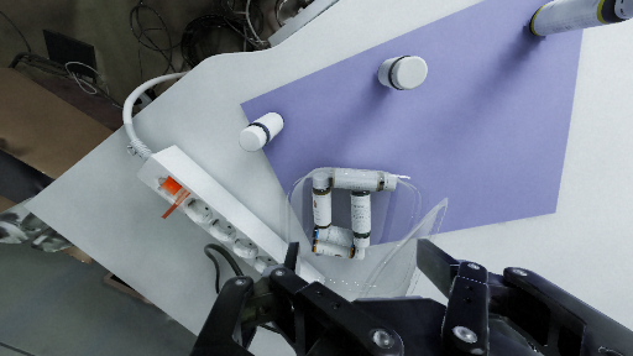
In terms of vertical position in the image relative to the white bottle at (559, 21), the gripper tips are further down.
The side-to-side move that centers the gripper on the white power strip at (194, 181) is 188 mm left.
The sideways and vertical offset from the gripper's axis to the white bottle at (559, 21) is 153 mm right and 172 mm up.
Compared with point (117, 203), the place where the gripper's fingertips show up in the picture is lower.
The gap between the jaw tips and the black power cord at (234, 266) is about 161 mm.
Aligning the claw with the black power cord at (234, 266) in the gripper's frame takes 127 mm left and 61 mm down.
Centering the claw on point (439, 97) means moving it 100 mm right and 132 mm up.
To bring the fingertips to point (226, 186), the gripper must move 159 mm left, 26 mm up and 143 mm forward.
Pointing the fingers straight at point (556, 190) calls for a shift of 262 mm right and 28 mm up.
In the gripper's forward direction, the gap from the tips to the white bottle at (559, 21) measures 7 mm.
